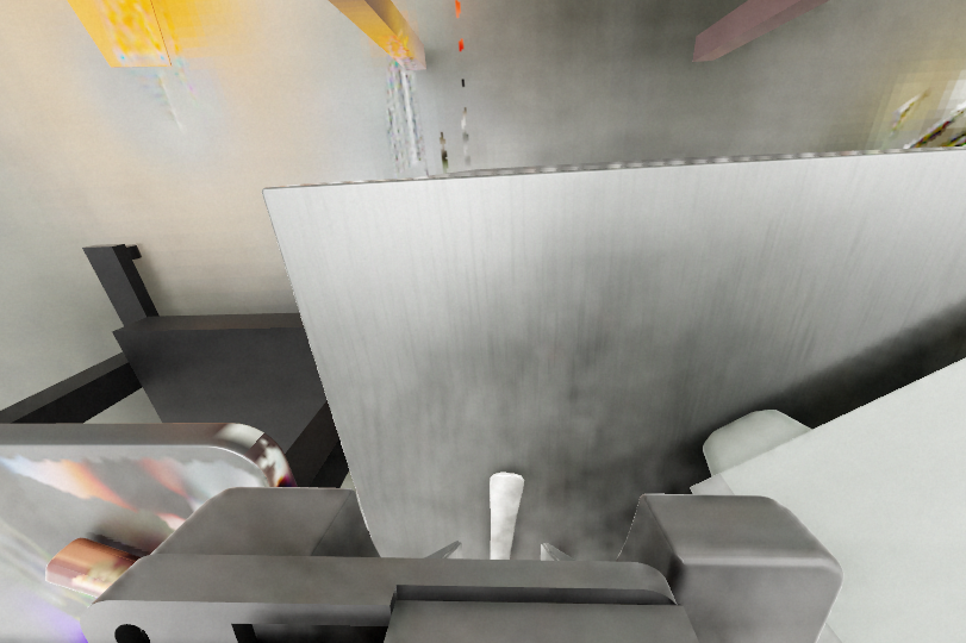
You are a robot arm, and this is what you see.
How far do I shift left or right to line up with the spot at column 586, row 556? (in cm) 4.8 cm right.
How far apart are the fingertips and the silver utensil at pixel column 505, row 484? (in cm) 3.7 cm.
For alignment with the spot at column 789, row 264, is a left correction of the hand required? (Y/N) N.
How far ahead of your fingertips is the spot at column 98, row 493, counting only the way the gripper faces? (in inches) 1.2 in.
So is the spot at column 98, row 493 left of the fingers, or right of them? Left.
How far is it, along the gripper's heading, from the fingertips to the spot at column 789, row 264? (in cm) 2.6 cm.
